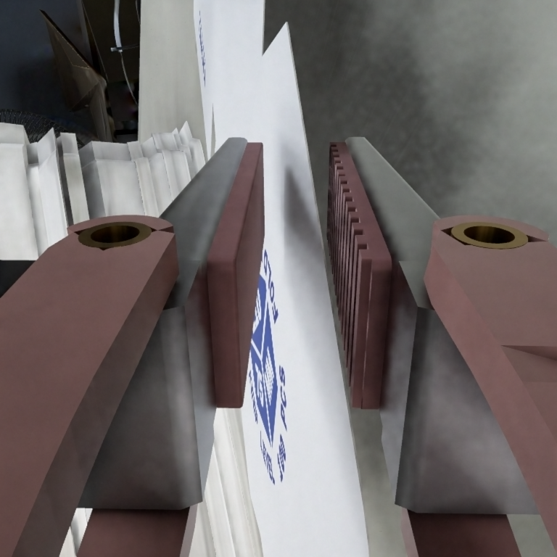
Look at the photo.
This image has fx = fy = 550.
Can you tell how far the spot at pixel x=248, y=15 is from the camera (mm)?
140
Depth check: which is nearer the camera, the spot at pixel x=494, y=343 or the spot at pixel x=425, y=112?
spot at pixel x=494, y=343
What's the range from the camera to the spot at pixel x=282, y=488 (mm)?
145
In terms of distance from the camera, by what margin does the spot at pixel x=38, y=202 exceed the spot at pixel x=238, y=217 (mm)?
304
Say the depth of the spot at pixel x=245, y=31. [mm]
147
